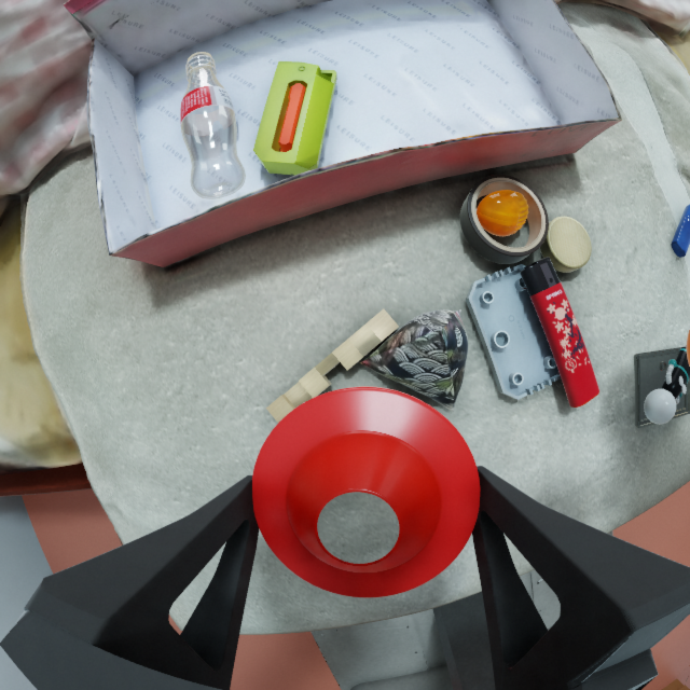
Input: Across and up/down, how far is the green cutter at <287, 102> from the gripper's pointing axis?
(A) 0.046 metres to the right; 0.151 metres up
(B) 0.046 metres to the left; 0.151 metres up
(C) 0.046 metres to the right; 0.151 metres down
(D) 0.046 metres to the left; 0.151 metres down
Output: (B)
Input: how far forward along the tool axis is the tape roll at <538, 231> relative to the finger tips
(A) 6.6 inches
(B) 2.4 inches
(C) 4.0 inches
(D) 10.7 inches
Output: (C)
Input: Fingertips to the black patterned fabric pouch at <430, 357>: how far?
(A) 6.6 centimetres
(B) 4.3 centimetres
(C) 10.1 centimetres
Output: (A)
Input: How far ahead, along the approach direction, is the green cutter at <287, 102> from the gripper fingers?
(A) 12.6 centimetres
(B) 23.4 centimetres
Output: (A)
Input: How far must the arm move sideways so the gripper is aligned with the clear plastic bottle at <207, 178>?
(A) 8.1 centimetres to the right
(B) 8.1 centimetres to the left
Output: (B)
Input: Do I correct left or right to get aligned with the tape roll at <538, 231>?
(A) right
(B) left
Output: (A)
